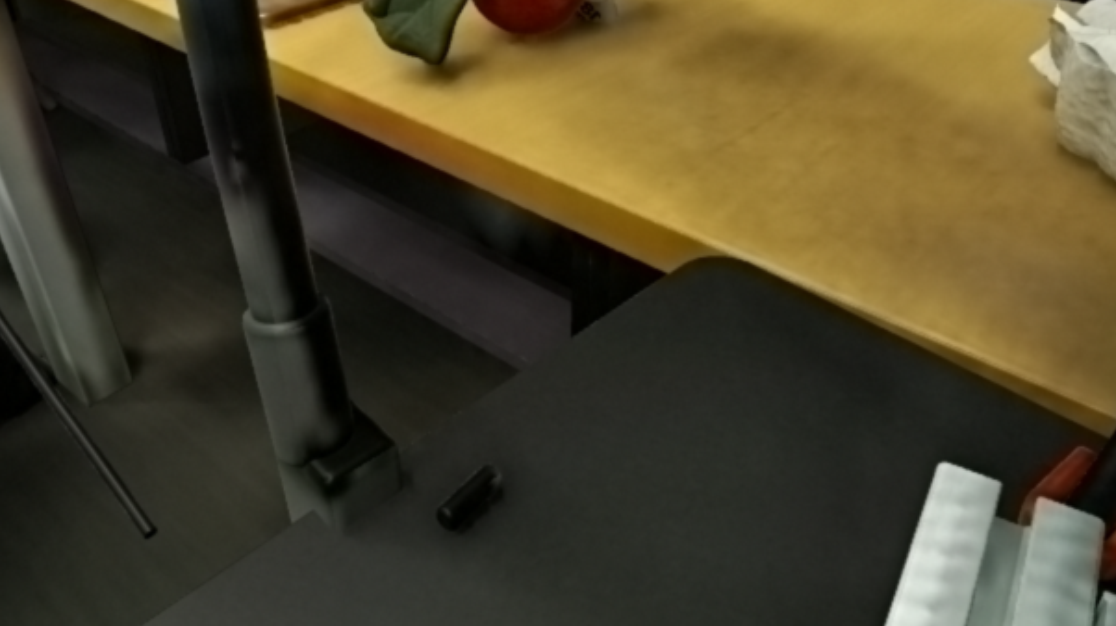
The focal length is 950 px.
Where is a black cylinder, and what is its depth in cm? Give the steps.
Position in the image: (468, 497)
Opposite edges: (441, 523), (498, 470)
Size in the image = √((498 − 441)² + (523 − 470)²) = 78 px
Physical size ≈ 2.5 cm
Depth = focal length × physical size ÷ size in the image = 950 × 2.5 ÷ 78 = 30.4 cm
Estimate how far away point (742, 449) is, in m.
0.322
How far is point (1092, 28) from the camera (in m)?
0.503
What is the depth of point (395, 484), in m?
0.305
